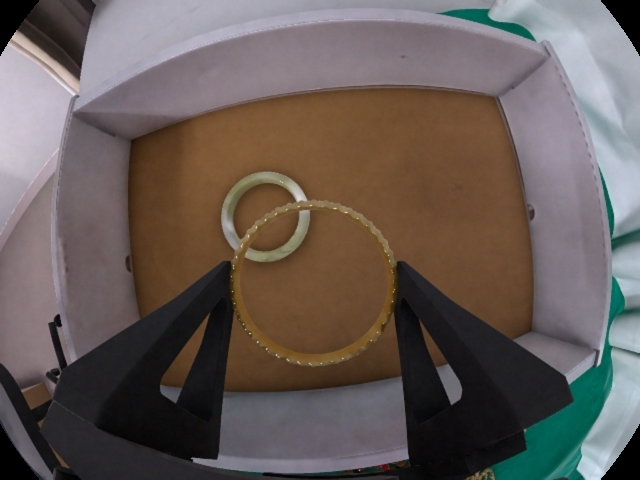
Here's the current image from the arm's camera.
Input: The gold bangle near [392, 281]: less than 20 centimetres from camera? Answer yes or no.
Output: Yes.
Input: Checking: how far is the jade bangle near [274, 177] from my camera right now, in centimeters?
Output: 21.2 centimetres.
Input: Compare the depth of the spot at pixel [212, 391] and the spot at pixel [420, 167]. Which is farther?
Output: The spot at pixel [420, 167].
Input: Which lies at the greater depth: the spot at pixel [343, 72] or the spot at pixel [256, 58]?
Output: The spot at pixel [343, 72].
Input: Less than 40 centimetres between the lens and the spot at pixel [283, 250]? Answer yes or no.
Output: Yes.
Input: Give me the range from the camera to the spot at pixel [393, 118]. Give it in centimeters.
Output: 22.9 centimetres.
